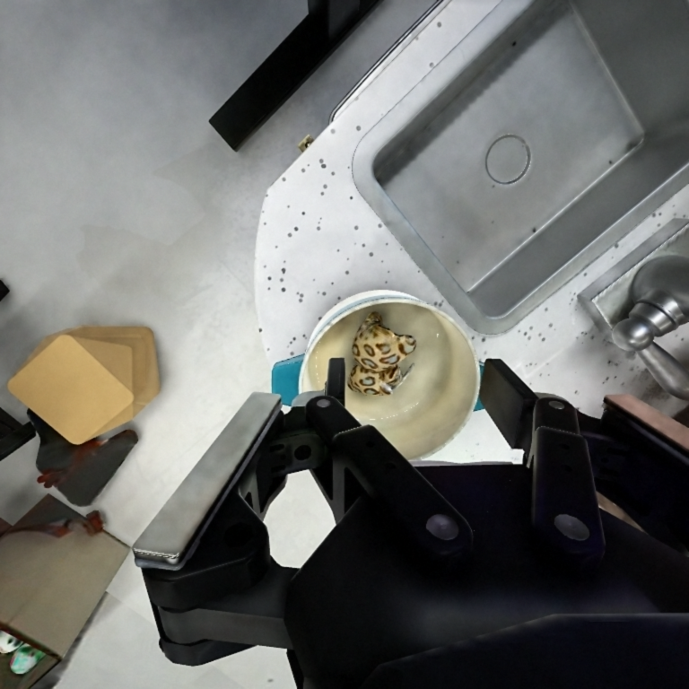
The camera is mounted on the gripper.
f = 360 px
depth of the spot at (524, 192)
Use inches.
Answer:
I'd estimate 13.2 in.
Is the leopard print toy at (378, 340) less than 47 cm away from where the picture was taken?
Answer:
yes
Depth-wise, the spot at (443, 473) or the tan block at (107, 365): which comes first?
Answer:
The nearer one is the spot at (443, 473).
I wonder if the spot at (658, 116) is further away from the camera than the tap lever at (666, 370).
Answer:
yes
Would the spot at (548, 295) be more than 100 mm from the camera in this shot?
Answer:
yes
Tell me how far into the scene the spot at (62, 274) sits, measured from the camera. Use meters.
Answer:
The spot at (62, 274) sits about 0.808 m away.
